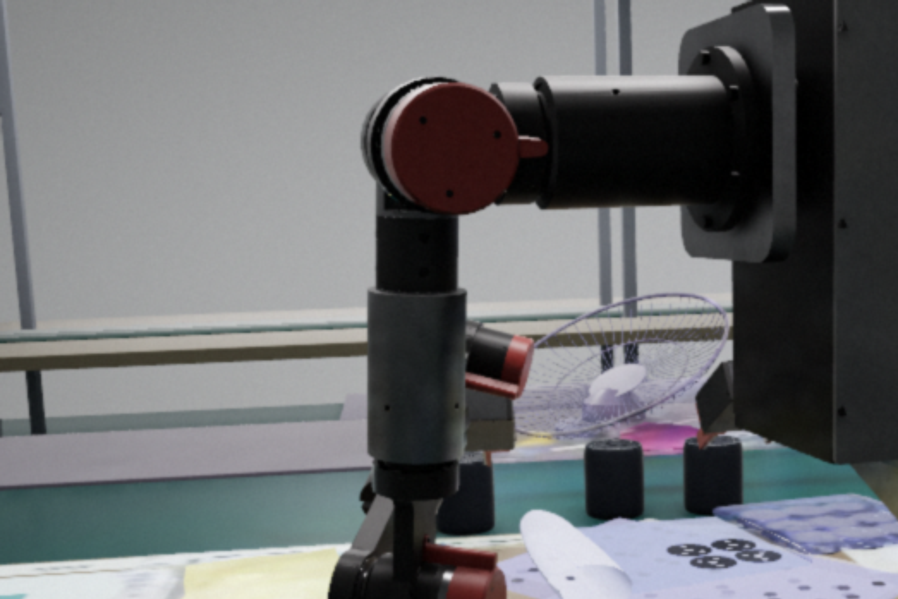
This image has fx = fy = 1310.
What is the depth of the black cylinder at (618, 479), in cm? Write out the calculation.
Real size ≈ 7.0 cm
Opposite edges: (583, 479), (643, 479)
Apparent size = 643 − 583 = 60 px
Depth = focal length × real size ÷ apparent size = 1310 × 7.0 ÷ 60 = 152.8 cm
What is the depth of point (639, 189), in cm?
81.0
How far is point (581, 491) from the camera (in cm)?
168.1
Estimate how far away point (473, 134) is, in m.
0.739
